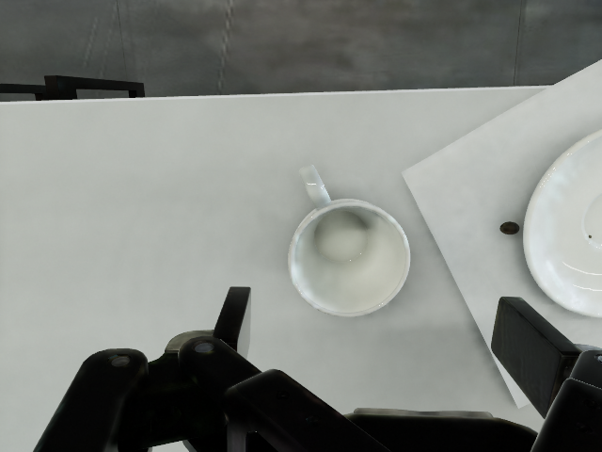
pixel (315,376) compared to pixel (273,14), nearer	pixel (315,376)
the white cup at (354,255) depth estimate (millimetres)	277
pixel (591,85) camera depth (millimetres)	255
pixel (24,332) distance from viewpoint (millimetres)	294
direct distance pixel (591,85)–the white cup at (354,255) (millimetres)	165
